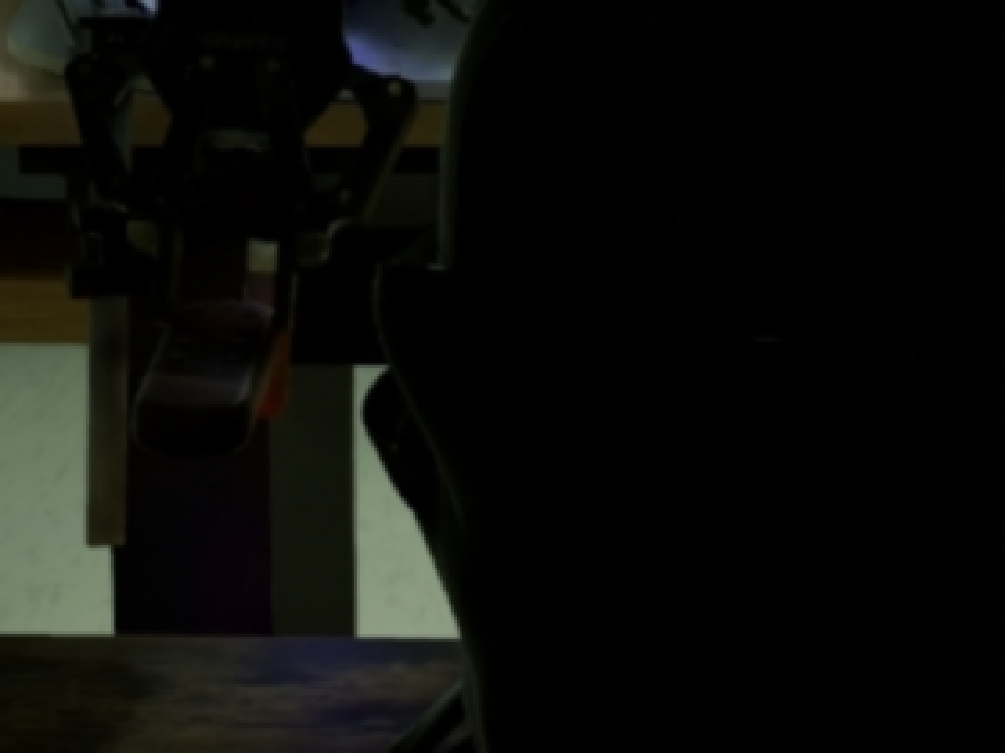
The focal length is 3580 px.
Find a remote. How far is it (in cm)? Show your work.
Pixel: (222, 372)
Edges: (152, 360), (262, 397)
Size in the image = √((262 − 152)² + (397 − 360)²) = 116 px
Real size ≈ 4.5 cm
Depth = focal length × real size / size in the image = 3580 × 4.5 / 116 = 138.9 cm
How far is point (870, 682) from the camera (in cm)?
101.6
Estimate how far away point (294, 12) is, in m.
1.394
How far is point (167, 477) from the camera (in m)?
1.751
